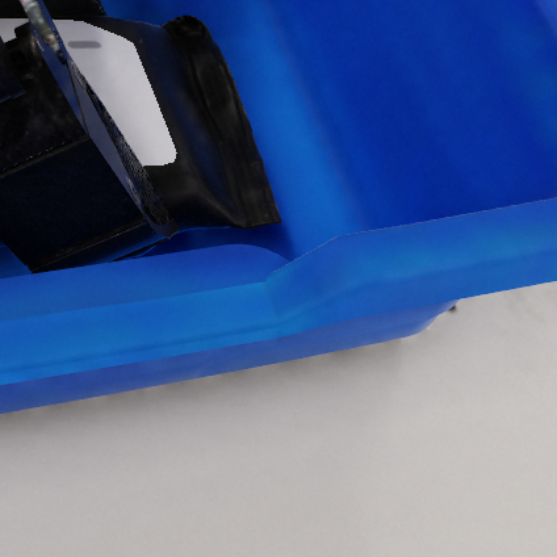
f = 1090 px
more remote of the surface at (54, 531) and the surface at (484, 304):
The surface at (484, 304)
point-to-point distance the surface at (243, 124)–the surface at (22, 80):
11.5 centimetres
the surface at (523, 296) distance from viewpoint:
29.2 centimetres
distance from the surface at (54, 531) to the surface at (523, 296):
13.6 centimetres
